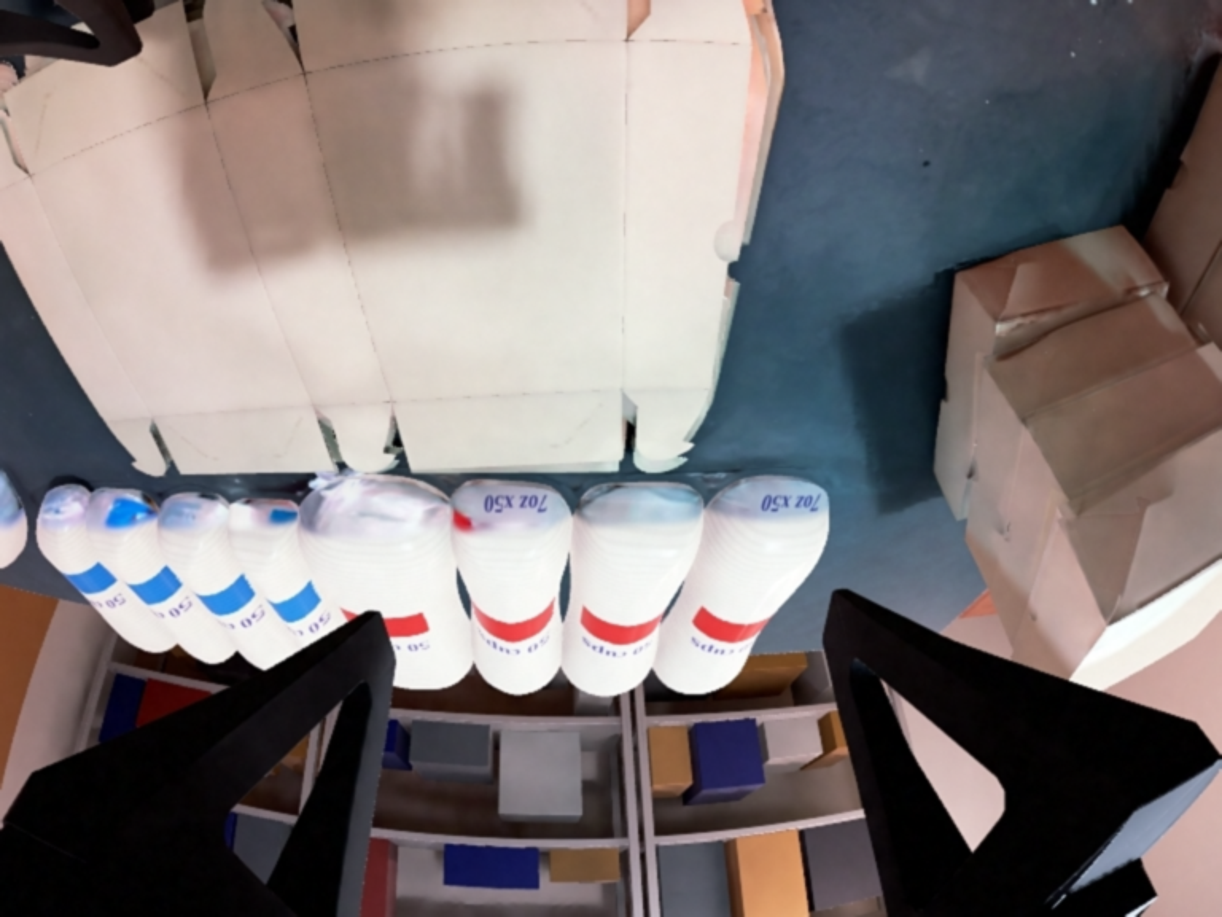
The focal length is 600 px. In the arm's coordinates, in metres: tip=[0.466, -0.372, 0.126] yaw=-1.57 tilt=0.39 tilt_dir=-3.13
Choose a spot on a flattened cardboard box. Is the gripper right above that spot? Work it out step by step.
Flattened cardboard box: at (427, 185)
Going straight down, the gripper lands at: (588, 195)
Error right in the picture ≈ -0.071 m
Error up in the picture ≈ 0.012 m
Picture right, in the arm's axes = (cos(yaw), sin(yaw)) = (cos(-1.57), sin(-1.57)) = (0.001, -1.000)
Picture up, in the arm's axes = (-sin(yaw), cos(yaw)) = (1.000, 0.001)
Move = error right × picture right + error up × picture up = -0.071 × (0.001, -1.000) + 0.012 × (1.000, 0.001) = (0.012, 0.071) m
Target = tip + move = (0.466, -0.372) + (0.012, 0.071) = (0.478, -0.301) m
Length of the move = √(0.012² + 0.071²) = 0.072 m
Lined up (within 0.02 m)? 0.072 ≥ 0.02, so no
